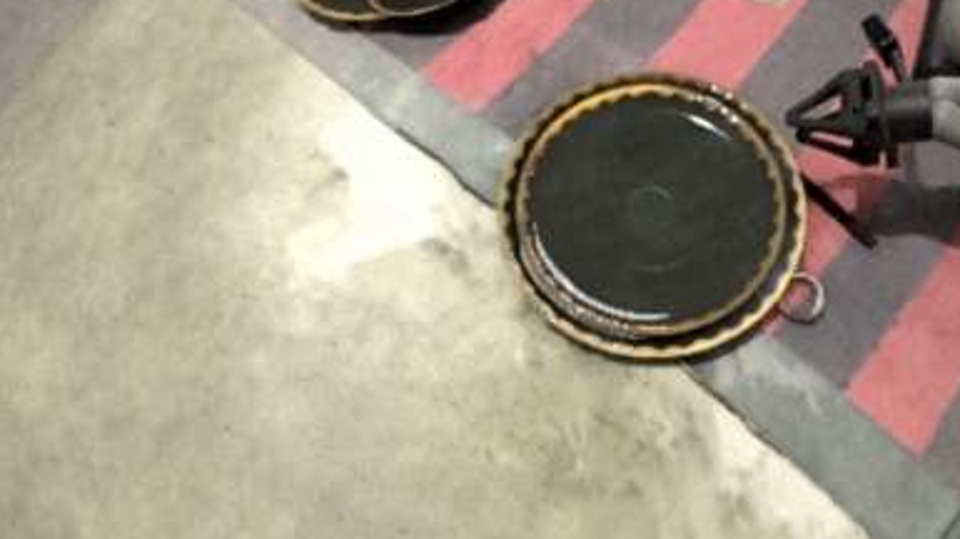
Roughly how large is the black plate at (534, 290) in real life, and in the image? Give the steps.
Physical size ≈ 34.4 cm
Edge pixels: (498, 213), (805, 213)
Apparent size = 805 - 498 = 307 px
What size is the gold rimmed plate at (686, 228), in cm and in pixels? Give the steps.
Physical size ≈ 30.1 cm
Edge pixels: (516, 209), (785, 209)
Apparent size = 785 - 516 = 269 px
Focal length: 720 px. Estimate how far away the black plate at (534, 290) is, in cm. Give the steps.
Depth = focal length * physical size / apparent size = 720 * 34.4 / 307 = 80.7 cm
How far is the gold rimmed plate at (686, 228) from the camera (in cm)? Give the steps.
Depth = focal length * physical size / apparent size = 720 * 30.1 / 269 = 80.6 cm
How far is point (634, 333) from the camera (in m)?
0.731
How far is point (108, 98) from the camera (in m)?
1.060
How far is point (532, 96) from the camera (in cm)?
88.6
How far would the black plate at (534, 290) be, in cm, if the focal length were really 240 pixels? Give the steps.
Depth = focal length * physical size / apparent size = 240 * 34.4 / 307 = 26.9 cm
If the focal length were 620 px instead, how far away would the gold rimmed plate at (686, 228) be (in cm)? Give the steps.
Depth = focal length * physical size / apparent size = 620 * 30.1 / 269 = 69.4 cm
